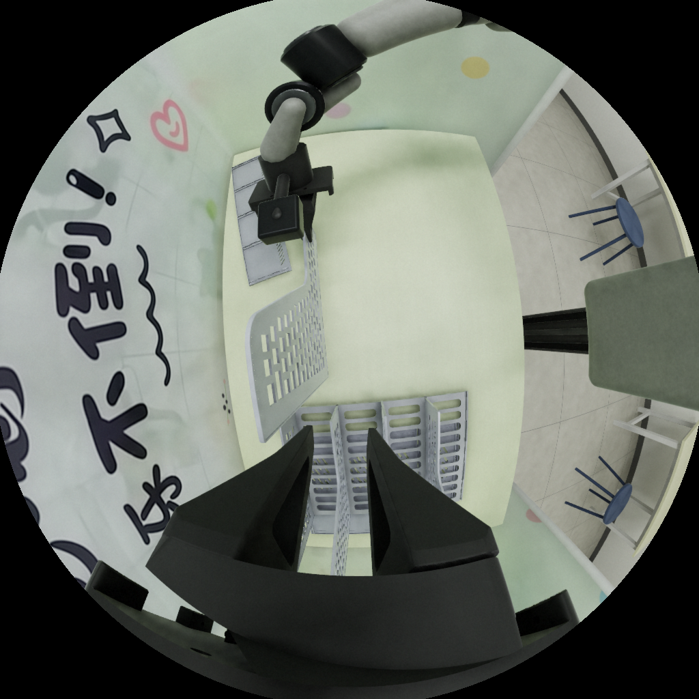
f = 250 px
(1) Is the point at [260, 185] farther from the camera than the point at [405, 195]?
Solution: No.
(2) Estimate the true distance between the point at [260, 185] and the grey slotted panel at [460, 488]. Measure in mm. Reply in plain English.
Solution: Best guess: 629 mm.
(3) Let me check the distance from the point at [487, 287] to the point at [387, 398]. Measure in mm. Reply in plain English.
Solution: ~286 mm
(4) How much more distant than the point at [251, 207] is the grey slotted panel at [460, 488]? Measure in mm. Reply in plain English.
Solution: About 175 mm further away.
